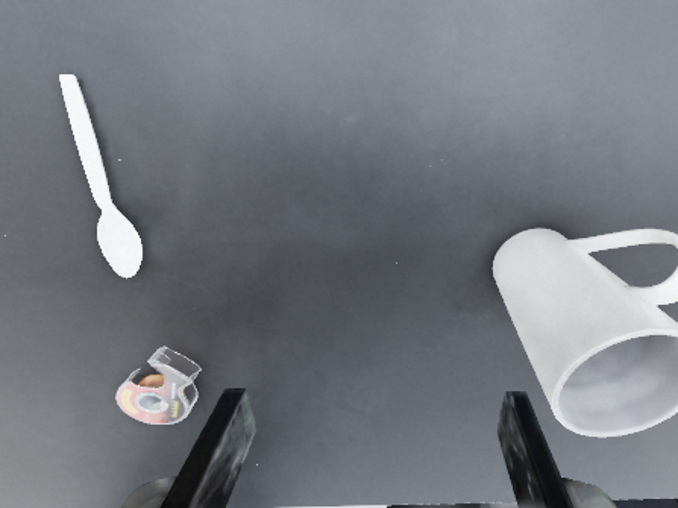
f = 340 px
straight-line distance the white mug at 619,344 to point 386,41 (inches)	10
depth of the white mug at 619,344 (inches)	8
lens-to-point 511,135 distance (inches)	9
